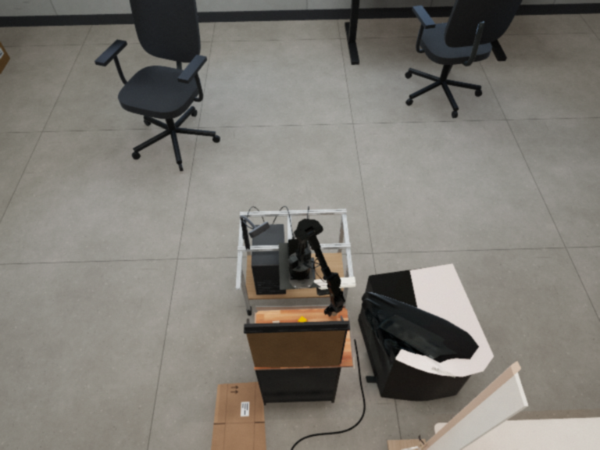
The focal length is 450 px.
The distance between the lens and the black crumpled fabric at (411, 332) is 1.88 m.
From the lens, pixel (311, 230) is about 1.71 m away.
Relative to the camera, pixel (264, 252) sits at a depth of 2.20 m.
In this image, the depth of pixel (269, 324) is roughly 1.48 m.
